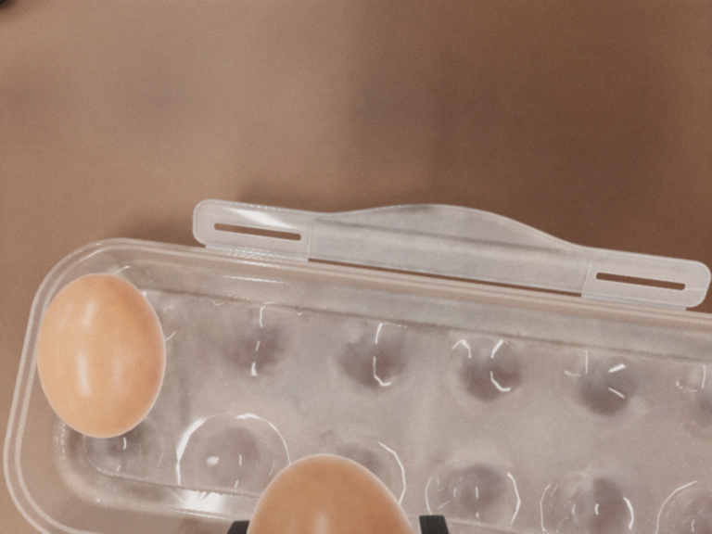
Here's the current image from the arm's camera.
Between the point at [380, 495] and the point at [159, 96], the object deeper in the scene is the point at [159, 96].
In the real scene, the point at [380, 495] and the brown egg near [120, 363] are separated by 10.7cm, point to point.
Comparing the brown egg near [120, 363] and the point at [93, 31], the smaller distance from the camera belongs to the brown egg near [120, 363].
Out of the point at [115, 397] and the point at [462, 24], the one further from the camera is the point at [462, 24].
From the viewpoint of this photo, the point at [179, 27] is 24.8cm away.
